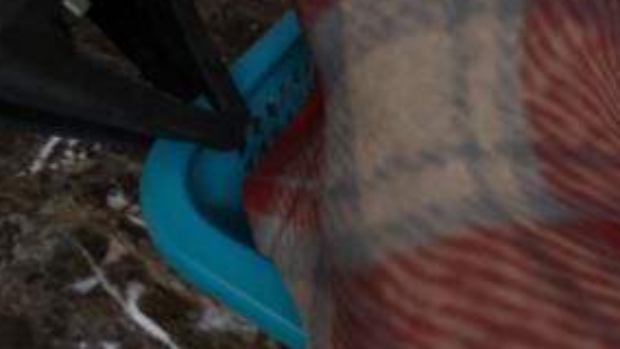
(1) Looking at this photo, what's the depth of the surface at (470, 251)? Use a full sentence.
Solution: Seen from the camera, the surface at (470, 251) lies at a depth of 56 mm.
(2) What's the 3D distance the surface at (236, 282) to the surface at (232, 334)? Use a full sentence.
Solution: A straight line from the surface at (236, 282) to the surface at (232, 334) would be 148 mm long.
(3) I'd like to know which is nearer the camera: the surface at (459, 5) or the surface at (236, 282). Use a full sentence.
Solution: Of the surface at (236, 282) and the surface at (459, 5), the one nearer the lens is the surface at (459, 5).
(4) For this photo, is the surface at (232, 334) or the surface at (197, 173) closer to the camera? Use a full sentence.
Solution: Looking at the surface at (232, 334) and the surface at (197, 173), what sits nearer the lens is the surface at (197, 173).
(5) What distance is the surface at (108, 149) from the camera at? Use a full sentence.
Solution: Seen from the camera, the surface at (108, 149) lies at a depth of 287 mm.
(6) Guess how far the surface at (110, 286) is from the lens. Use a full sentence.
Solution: The z-distance from the camera to the surface at (110, 286) is 237 mm.
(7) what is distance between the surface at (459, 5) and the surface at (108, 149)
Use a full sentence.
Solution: Measured in 3D, the distance from the surface at (459, 5) to the surface at (108, 149) is 276 mm.
